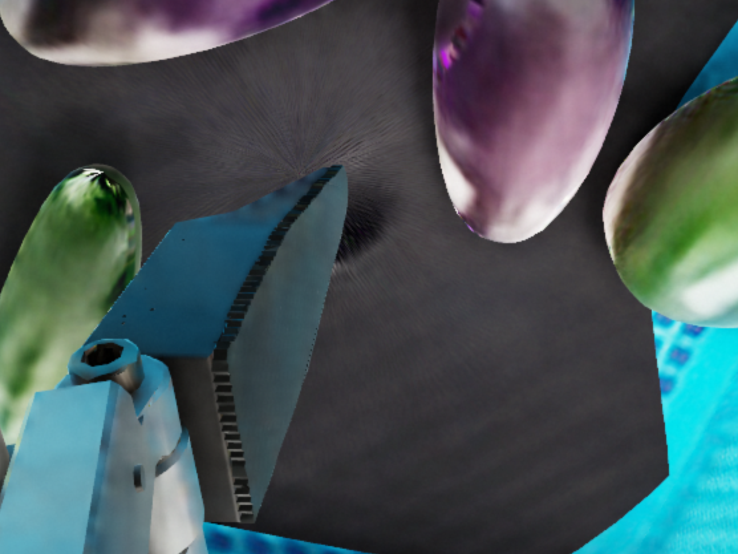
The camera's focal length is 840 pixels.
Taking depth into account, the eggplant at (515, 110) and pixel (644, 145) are 1.8 inches apart.
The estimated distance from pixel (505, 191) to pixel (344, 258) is 1.9 inches.
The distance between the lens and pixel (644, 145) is 7.6 inches.
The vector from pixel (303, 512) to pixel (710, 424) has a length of 4.9 inches.
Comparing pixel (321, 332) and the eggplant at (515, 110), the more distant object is pixel (321, 332).
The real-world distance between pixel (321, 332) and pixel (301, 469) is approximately 1.6 inches.
